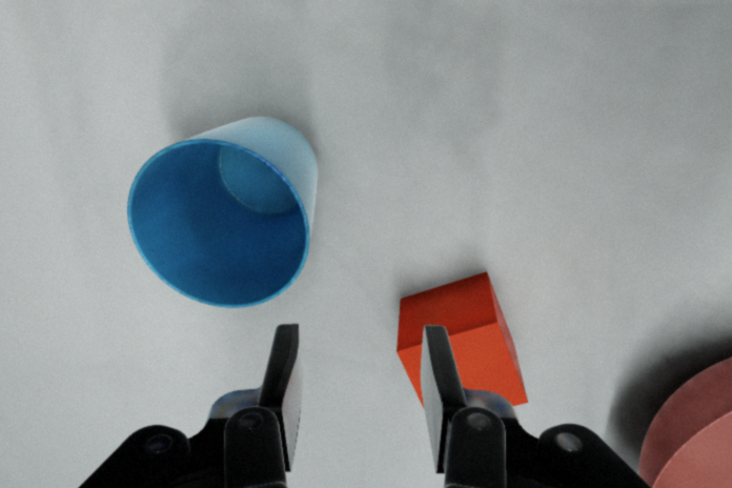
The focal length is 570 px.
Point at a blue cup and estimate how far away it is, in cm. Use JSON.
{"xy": [251, 238], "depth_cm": 30.0}
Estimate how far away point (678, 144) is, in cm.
28.8
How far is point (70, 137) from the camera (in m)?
0.317
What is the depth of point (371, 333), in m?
0.357
